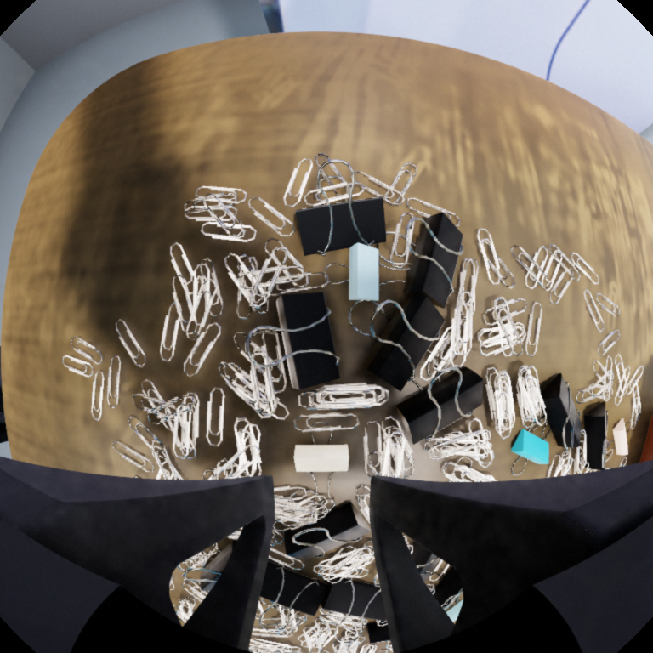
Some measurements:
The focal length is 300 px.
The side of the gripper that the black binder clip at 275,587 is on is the left.
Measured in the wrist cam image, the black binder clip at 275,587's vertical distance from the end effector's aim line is 6 centimetres down.
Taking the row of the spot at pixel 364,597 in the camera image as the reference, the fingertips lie above it.
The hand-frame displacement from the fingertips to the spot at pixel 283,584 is 2 centimetres left, 6 centimetres down and 2 centimetres forward.
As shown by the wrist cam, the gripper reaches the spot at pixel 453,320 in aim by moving up.
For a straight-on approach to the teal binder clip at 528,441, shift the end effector 9 centimetres right and 0 centimetres up.
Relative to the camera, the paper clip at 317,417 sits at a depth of 11 centimetres.
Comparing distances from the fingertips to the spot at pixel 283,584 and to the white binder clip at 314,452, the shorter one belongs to the white binder clip at 314,452.
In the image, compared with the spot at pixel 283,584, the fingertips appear higher.
